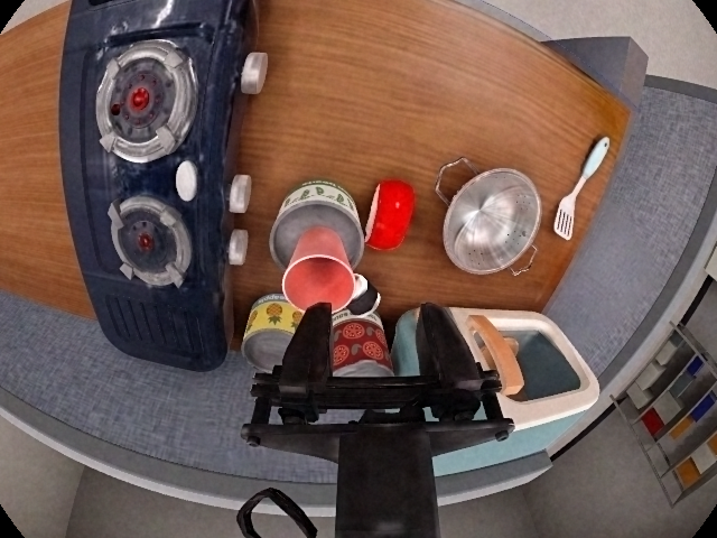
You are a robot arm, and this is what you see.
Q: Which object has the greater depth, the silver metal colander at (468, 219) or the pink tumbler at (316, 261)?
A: silver metal colander
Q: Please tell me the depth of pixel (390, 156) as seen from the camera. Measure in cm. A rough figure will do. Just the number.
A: 22
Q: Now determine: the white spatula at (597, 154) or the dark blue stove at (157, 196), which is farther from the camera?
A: white spatula
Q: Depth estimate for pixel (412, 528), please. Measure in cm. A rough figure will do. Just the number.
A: 6
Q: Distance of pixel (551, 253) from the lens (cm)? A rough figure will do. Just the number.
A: 29
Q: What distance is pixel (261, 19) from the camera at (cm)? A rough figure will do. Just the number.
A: 15
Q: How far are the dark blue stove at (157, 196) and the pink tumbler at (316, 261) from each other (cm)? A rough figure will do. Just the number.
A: 13
